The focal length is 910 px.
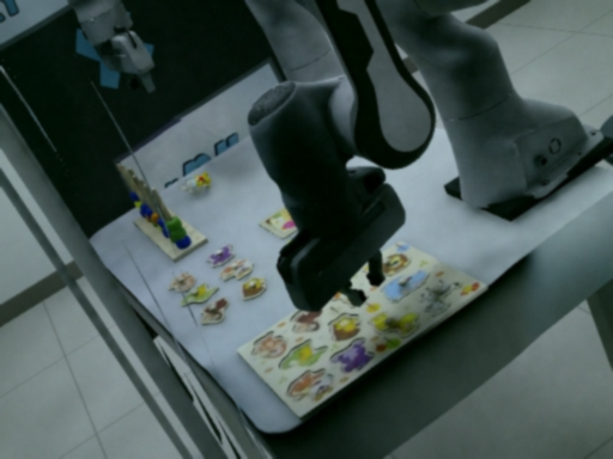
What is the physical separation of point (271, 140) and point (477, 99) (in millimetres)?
344

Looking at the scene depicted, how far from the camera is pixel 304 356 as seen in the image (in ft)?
3.978

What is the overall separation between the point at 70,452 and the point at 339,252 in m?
1.851

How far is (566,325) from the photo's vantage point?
222.3 centimetres

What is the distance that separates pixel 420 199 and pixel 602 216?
12.23 inches

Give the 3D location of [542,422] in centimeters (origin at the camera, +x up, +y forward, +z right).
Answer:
(-42.1, 198.5, 51.5)

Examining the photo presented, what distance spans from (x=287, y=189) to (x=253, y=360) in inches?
11.29

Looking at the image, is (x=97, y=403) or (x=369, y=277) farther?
(x=97, y=403)

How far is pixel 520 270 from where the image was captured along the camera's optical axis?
1199 mm

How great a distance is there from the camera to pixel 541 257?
3.969 feet

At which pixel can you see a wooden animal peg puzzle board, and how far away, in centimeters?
[311, 362], 119.4 centimeters

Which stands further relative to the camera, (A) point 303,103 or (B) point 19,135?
(A) point 303,103

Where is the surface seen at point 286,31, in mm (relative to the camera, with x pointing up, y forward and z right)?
(385, 1772, -38)

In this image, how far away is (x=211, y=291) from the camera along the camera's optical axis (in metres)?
1.490

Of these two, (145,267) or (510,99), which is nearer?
(510,99)

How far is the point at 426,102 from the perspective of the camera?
102.6cm

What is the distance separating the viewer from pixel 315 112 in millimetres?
1068

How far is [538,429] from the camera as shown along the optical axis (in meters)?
1.973
